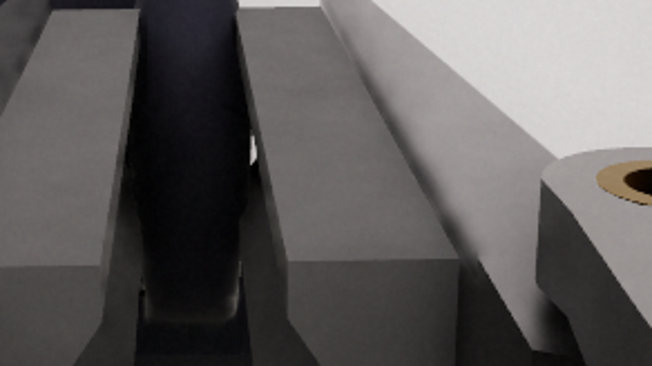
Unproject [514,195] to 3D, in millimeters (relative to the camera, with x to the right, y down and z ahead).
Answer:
(9, 1, 66)

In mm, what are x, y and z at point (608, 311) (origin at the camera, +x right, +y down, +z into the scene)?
(9, 4, 42)

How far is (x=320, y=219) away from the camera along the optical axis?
0.064 meters

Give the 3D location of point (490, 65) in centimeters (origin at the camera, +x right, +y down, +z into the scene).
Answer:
(2.0, -1.4, 16.6)

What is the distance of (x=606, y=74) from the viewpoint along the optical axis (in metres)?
0.167

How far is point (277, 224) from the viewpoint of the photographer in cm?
6.5

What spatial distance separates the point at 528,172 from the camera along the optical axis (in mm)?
69

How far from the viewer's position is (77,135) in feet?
0.254

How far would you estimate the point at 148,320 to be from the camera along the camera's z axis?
0.394ft

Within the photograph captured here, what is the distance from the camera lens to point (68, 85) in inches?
3.50

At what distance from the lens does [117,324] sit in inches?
3.50

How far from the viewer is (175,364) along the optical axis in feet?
0.408

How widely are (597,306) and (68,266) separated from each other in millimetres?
24
